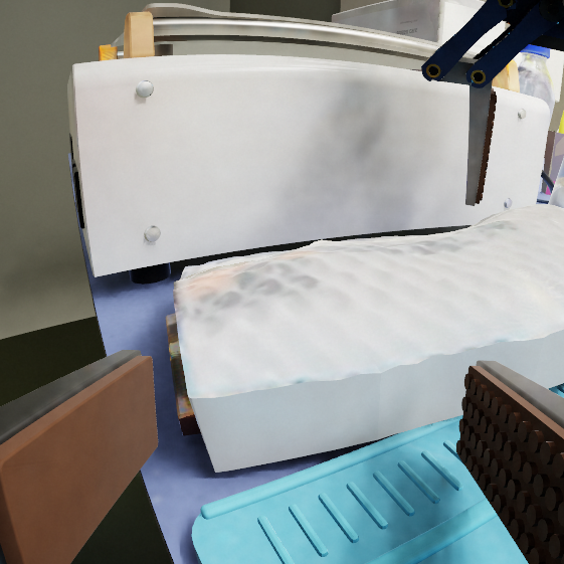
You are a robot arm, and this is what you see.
range to the white wrapped package near 369,372: 9.9cm
camera-to-pixel 162,359 distance: 15.3cm
distance from camera to pixel 96,120: 16.7cm
pixel 164,90 camera range: 17.5cm
lens-to-pixel 274,503 distance: 9.0cm
pixel 162,359–the white wrapped package near 369,372 distance: 8.0cm
pixel 370,273 z distance from camera: 12.9cm
pixel 352,137 depth estimate: 21.9cm
